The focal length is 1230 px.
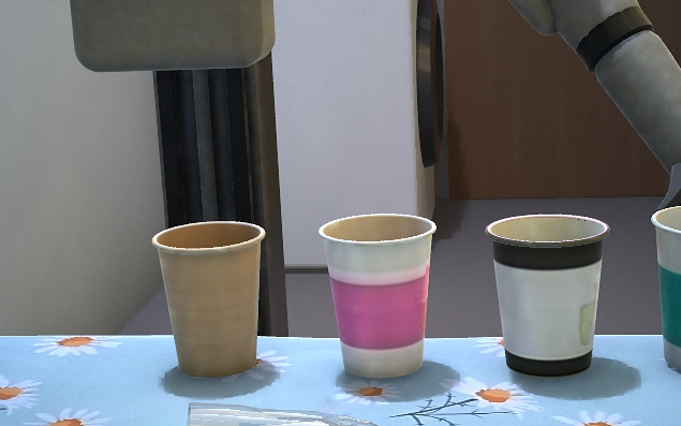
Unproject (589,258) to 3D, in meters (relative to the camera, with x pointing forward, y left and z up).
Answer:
(0.756, -0.153, -0.028)

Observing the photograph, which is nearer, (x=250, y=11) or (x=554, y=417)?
(x=554, y=417)

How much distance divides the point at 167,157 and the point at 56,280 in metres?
1.061

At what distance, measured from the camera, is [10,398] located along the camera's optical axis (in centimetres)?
78.5

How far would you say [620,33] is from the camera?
39.50 inches

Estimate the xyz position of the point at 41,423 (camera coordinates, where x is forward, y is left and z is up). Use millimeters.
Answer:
(743, 181, -127)

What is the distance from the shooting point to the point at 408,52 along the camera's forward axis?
2716 mm

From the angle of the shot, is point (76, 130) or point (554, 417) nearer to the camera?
point (554, 417)

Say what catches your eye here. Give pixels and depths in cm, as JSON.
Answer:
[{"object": "white paper cup", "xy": [373, 246], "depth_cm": 75.8}, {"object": "brown paper cup", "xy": [198, 309], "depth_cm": 78.9}]

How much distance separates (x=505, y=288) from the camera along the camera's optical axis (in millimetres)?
772

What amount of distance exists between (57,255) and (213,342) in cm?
145.9

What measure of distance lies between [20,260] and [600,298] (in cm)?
121.3

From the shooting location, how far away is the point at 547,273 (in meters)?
0.752

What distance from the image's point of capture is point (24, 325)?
204.2 centimetres

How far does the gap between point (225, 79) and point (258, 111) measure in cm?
5.0

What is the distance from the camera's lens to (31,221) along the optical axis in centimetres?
207.9

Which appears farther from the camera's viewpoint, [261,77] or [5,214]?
[5,214]

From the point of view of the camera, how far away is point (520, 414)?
28.38 inches
